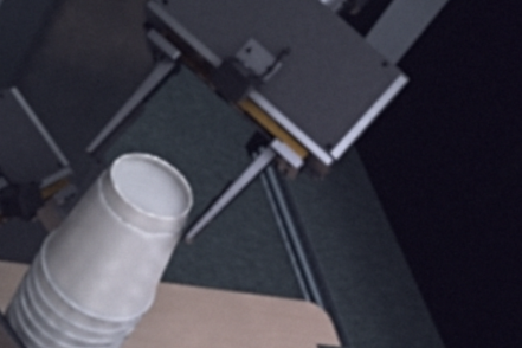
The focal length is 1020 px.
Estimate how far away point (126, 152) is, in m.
2.436
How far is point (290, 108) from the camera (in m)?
0.671
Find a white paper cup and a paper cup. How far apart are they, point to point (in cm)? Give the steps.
White paper cup: pixel (97, 252), depth ≈ 67.0 cm
Paper cup: pixel (34, 300), depth ≈ 71.3 cm
Difference in the image plane ≈ 6.2 cm
Depth difference = 71.3 - 67.0 = 4.3 cm
Total distance = sqrt(difference in the image plane^2 + depth difference^2) = sqrt(6.2^2 + 4.3^2) = 7.5 cm
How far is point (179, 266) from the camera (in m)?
2.274
